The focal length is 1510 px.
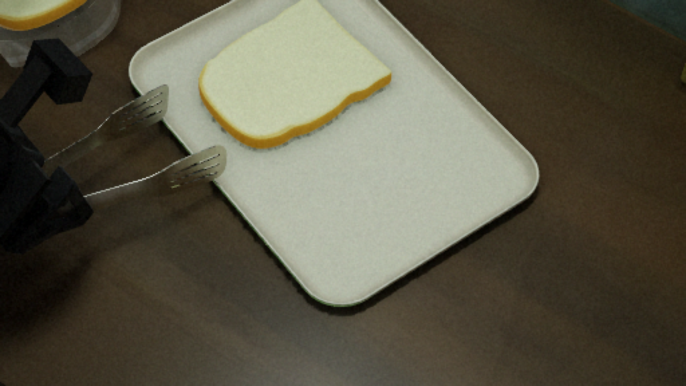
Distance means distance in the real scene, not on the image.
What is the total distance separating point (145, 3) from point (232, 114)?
6.26 inches

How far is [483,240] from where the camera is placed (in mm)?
1180

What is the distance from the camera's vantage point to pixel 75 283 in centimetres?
114.7

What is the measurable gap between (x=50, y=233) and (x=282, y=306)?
0.182 metres

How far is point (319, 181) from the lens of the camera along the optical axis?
1.205 m

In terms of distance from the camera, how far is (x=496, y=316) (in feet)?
3.742

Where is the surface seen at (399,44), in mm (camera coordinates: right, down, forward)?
(49, -127, 1290)

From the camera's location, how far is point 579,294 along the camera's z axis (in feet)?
3.787

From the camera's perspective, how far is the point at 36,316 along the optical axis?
1.129 m

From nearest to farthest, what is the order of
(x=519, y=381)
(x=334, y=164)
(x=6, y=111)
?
(x=6, y=111) → (x=519, y=381) → (x=334, y=164)

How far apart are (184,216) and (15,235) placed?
0.171 m

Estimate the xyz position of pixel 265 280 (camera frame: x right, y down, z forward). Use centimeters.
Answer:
(-5.9, 6.7, 115.3)

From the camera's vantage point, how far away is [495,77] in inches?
50.28

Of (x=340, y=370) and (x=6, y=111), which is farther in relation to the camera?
(x=340, y=370)

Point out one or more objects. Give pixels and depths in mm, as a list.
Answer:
- clear plastic film [83, 42]: 1279 mm
- white bread slice [299, 46]: 1268 mm

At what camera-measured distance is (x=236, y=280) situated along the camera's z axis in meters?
1.152

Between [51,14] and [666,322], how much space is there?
57.2 cm

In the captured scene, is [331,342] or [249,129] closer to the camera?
[331,342]
